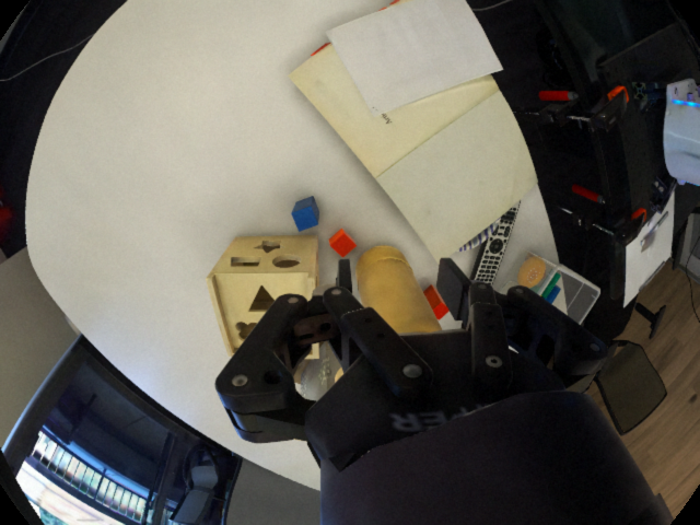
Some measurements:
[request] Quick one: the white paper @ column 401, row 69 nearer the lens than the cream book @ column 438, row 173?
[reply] yep
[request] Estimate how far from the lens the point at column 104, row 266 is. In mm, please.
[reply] around 448 mm
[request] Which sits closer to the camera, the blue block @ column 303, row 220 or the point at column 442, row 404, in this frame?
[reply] the point at column 442, row 404
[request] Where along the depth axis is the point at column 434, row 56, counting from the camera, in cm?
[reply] around 30.4 cm
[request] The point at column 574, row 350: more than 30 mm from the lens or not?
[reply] yep
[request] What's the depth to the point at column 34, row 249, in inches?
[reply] around 15.9 in
